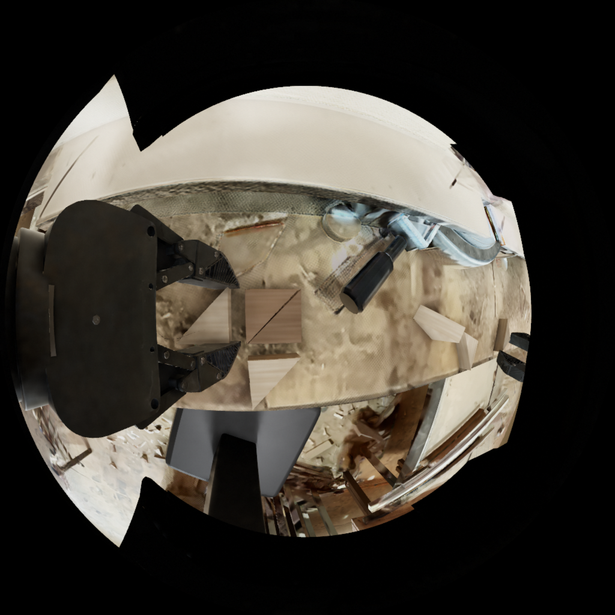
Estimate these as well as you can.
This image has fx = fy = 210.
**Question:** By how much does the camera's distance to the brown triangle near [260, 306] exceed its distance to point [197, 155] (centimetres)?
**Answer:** 6.6 cm

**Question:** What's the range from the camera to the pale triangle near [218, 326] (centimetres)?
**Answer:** 17.1 cm

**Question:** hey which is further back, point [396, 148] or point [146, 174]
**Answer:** point [396, 148]

